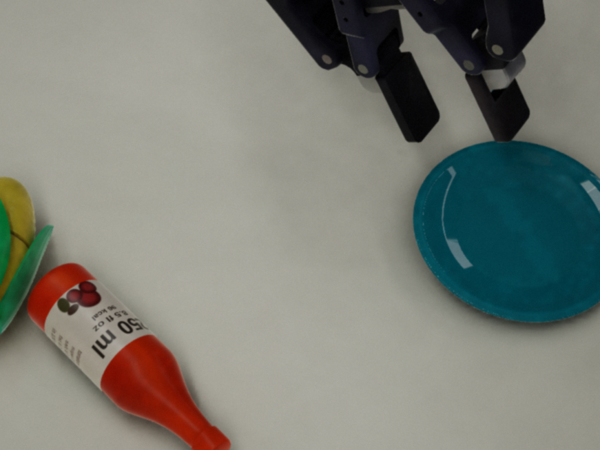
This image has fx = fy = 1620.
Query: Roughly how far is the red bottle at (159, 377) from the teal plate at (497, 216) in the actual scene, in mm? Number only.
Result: 185
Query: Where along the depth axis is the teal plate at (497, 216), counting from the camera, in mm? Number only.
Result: 750
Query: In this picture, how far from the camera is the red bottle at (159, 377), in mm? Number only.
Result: 663
